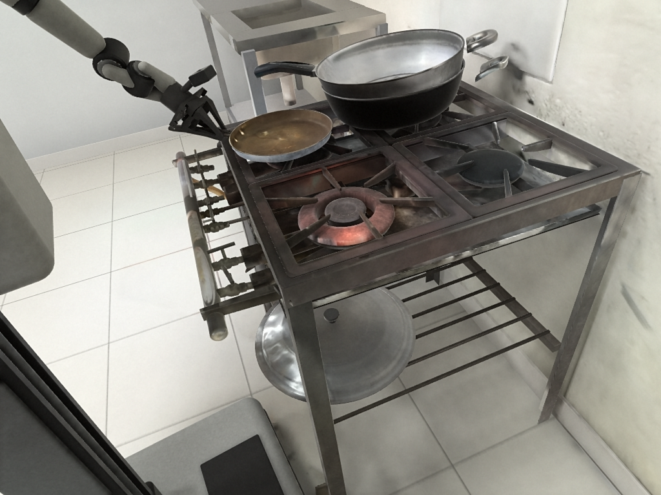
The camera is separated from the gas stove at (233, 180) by 102.0cm.
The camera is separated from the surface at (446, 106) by 94.2cm.
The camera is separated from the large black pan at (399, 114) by 90.1cm.
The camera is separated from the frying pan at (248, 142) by 97.5cm.
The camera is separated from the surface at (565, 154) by 86.0cm.
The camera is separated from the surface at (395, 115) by 90.2cm.
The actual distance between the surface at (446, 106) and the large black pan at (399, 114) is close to 11.8cm.
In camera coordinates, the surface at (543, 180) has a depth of 96.5cm.
